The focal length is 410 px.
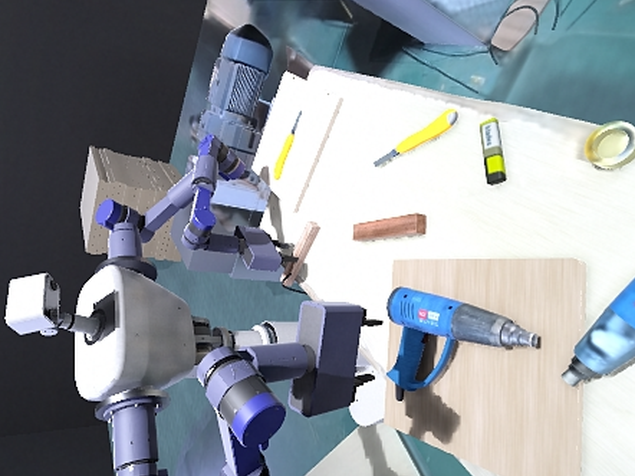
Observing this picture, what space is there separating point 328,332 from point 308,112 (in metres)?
0.85

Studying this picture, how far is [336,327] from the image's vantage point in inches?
21.50

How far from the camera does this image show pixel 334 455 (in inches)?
81.97

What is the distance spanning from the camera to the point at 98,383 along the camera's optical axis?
0.87 m

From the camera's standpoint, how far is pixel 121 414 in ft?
2.89

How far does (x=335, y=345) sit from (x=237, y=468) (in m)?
0.19

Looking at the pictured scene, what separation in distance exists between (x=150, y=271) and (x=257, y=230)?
0.34 meters

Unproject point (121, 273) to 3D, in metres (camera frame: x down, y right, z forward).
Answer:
(0.092, -0.506, 1.015)

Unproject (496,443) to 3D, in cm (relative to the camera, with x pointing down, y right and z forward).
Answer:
(33.2, 28.7, 66.2)

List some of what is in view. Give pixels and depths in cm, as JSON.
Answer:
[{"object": "blue heat gun", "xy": [424, 312], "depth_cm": 72.4}, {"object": "brown wooden block", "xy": [312, 232], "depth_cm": 113.1}]

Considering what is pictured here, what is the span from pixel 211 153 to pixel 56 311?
0.56 m

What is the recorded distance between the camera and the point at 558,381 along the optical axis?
1.986 ft

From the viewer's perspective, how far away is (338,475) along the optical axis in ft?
6.68

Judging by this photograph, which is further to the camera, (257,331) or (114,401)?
(257,331)

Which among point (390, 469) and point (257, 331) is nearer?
point (257, 331)

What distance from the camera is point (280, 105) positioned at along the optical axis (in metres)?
1.37

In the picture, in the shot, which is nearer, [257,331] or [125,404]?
[125,404]

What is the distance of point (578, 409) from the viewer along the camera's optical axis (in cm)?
58.2
